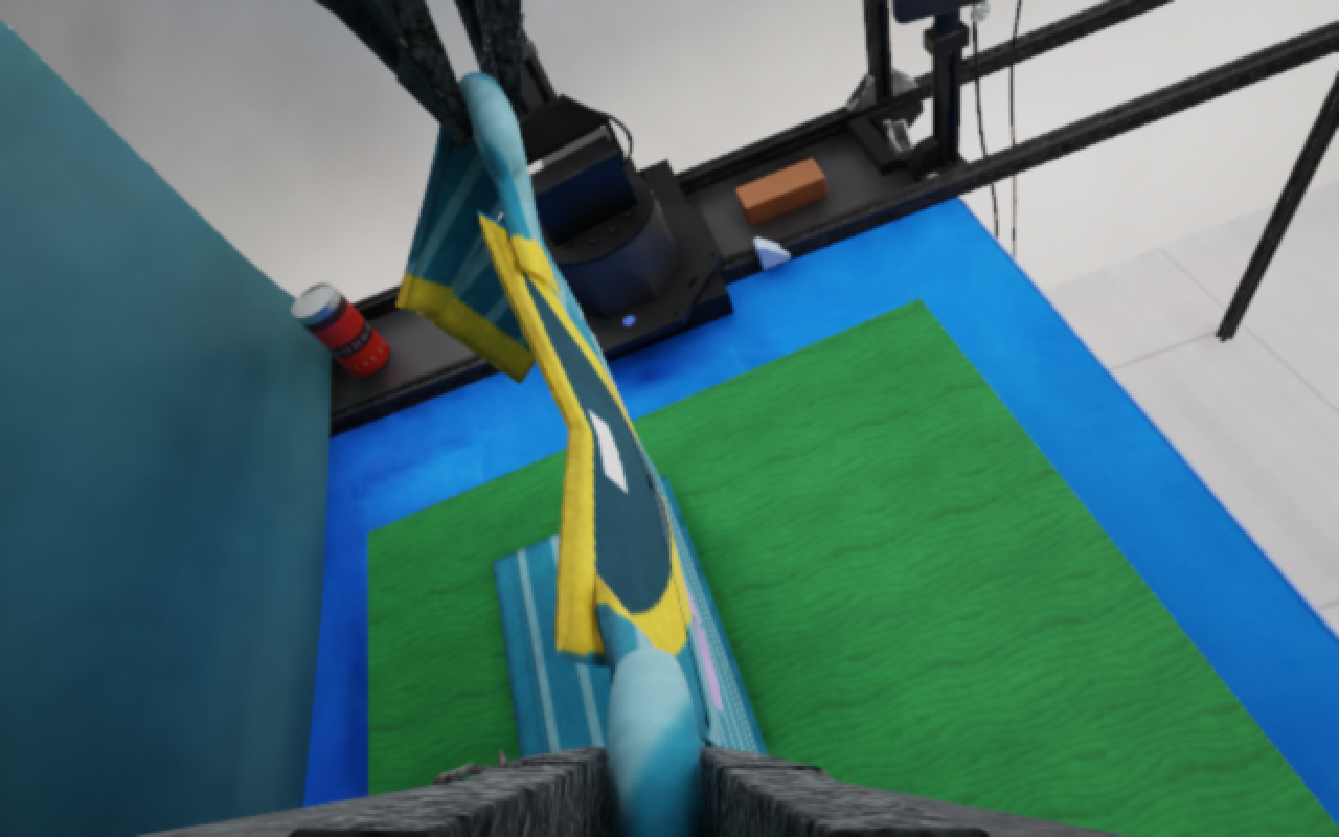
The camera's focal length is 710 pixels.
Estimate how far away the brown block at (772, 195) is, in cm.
74.2
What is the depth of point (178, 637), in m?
0.526
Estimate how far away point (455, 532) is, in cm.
53.2
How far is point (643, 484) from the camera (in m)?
0.227
